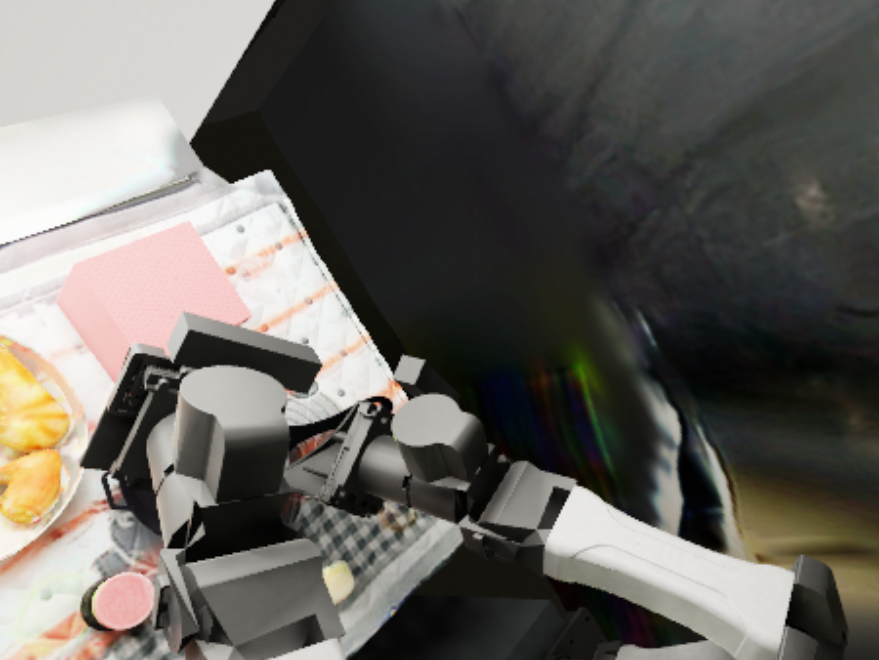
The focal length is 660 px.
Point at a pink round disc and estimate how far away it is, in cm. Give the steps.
Location: (120, 614)
Edges: (124, 572), (124, 628)
Size in the image = 628 - 572 = 56 px
True size ~ 4.4 cm
Distance from the camera = focal length * true size / size in the image = 660 * 4.4 / 56 = 51.9 cm
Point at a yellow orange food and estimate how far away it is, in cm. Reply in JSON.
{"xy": [36, 420], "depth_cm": 52.7}
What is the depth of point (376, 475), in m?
0.59
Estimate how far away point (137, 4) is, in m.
0.55
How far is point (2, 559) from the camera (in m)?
0.49
